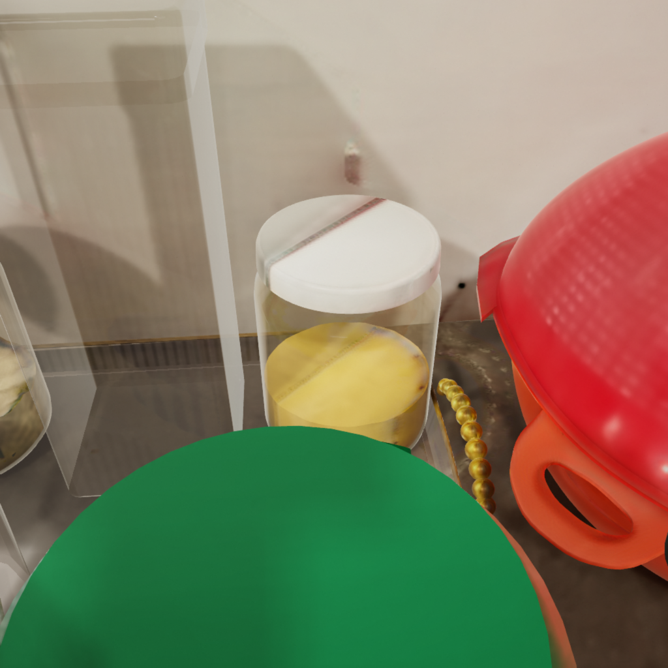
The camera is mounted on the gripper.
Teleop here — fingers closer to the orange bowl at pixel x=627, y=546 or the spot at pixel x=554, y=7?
The orange bowl.
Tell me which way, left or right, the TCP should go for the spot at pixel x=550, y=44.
Right.
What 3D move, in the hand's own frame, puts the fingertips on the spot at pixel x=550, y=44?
Right by 5.3 inches, up by 1.5 inches and forward by 15.1 inches.
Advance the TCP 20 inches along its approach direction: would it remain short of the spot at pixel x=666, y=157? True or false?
False.
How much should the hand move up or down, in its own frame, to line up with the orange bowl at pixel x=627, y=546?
Down by 4.8 inches.
